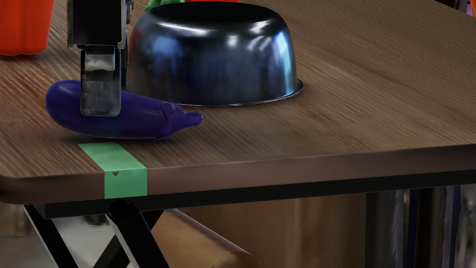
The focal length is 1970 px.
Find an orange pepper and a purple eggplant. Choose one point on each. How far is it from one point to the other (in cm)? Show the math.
Orange pepper: at (14, 6), depth ≈ 132.9 cm
Purple eggplant: at (153, 121), depth ≈ 111.7 cm
Difference in the image plane ≈ 11.8 cm
Depth difference = 132.9 - 111.7 = 21.2 cm
Straight-line distance = √(difference in the image plane² + depth difference²) = √(11.8² + 21.2²) = 24.3 cm
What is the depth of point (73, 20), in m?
1.053
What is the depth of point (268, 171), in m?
1.091
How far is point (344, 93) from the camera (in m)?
1.249
